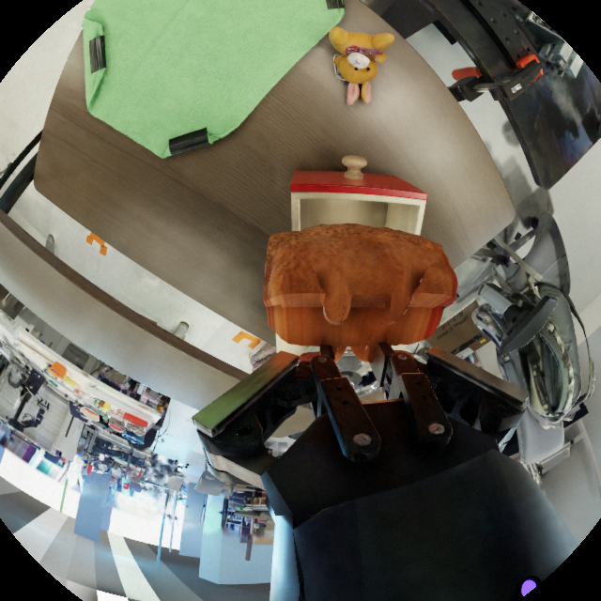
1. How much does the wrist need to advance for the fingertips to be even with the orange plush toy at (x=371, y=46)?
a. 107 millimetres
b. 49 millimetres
b. 49 millimetres
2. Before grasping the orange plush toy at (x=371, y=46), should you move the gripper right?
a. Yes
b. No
a. Yes
